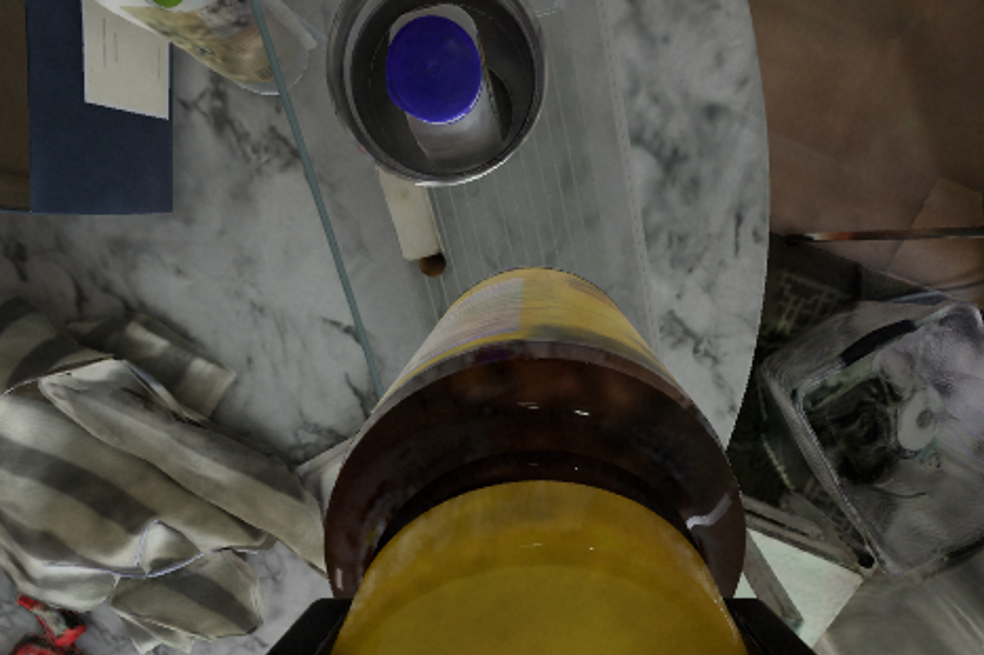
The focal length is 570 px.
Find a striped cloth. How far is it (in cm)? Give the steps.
Position in the image: (38, 464)
Endpoints: (1, 294), (227, 635)
Size in pixels = √((227 − 1)² + (635 − 294)²) = 409 px
Physical size ≈ 29.6 cm
Distance from the camera = focal length × physical size / size in pixels = 570 × 29.6 / 409 = 41.3 cm
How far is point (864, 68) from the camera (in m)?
1.03
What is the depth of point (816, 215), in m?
1.11
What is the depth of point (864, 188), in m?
1.09
